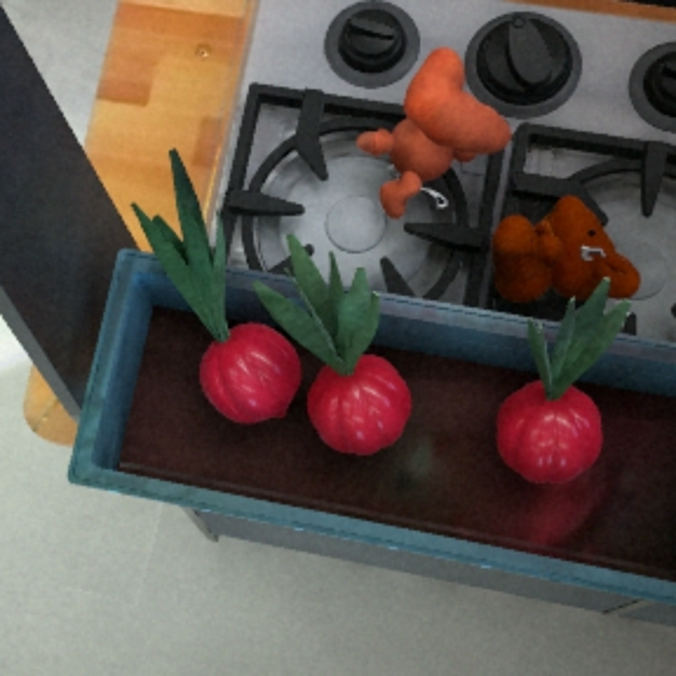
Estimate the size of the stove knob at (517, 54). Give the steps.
Actual size: about 4.8 cm
Opposite edges: (490, 28), (556, 93)
Size in pixels = sqrt((556 - 490)^2 + (93 - 28)^2) = 93 px
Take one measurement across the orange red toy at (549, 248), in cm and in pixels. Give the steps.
Actual size: about 5.9 cm
Opposite edges: (491, 250), (614, 247)
Size in pixels = sqrt((614 - 491)^2 + (250 - 247)^2) = 123 px
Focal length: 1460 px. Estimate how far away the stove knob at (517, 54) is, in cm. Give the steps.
Depth = focal length * actual size / size in pixels = 1460 * 4.8 / 93 = 75.4 cm
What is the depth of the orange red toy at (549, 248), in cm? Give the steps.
Depth = focal length * actual size / size in pixels = 1460 * 5.9 / 123 = 70.0 cm
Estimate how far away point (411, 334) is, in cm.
60.6
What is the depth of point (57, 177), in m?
0.53
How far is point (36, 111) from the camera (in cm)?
48.7
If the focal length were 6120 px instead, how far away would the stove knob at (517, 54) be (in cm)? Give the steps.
Depth = focal length * actual size / size in pixels = 6120 * 4.8 / 93 = 315.9 cm
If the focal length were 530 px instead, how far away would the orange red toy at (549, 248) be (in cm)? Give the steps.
Depth = focal length * actual size / size in pixels = 530 * 5.9 / 123 = 25.4 cm
